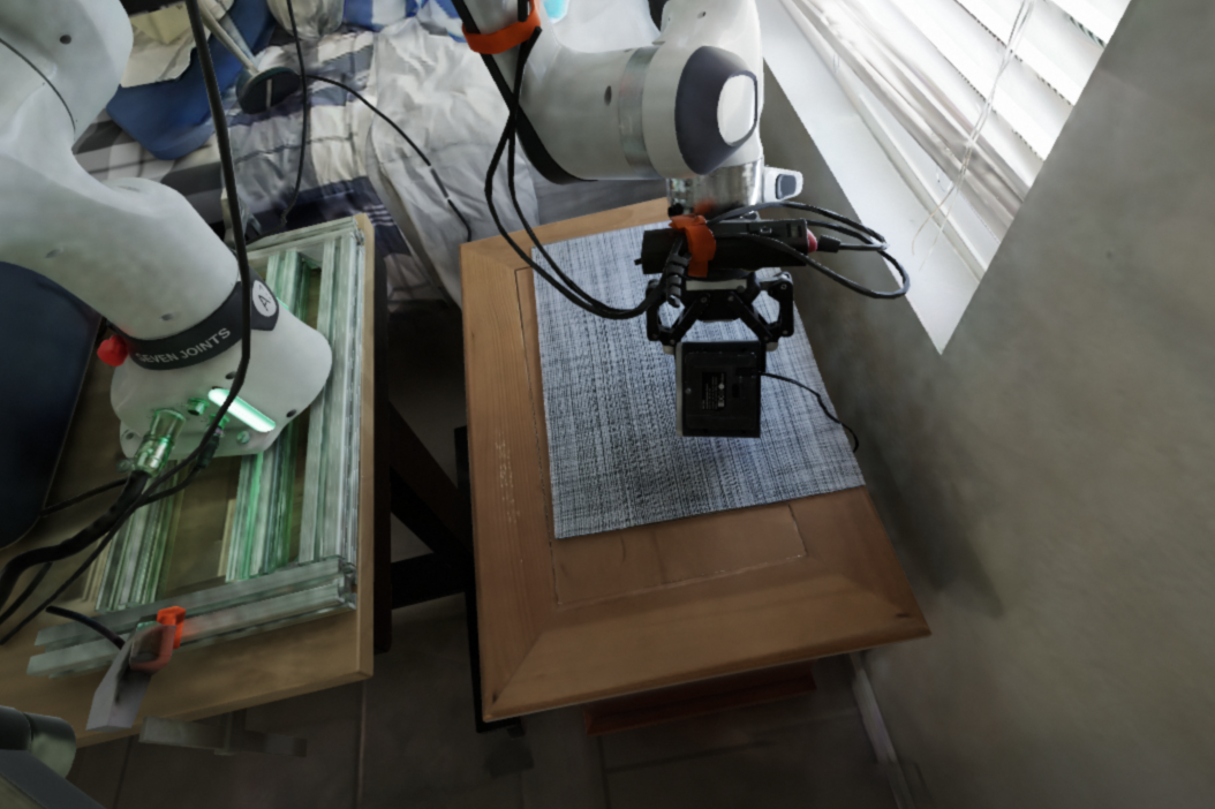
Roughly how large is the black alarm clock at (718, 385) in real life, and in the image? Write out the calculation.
Physical size: about 9.8 cm
Opposite edges: (718, 340), (718, 436)
Size in pixels = 436 - 340 = 96 px
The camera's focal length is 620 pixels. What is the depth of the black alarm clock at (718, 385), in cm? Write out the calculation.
Distance = focal length * physical size / size in pixels = 620 * 9.8 / 96 = 63.3 cm
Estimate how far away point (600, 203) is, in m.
1.201
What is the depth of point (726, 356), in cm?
61.8
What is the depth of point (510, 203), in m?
1.149
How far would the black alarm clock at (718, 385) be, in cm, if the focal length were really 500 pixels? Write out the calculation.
Distance = focal length * physical size / size in pixels = 500 * 9.8 / 96 = 51.0 cm
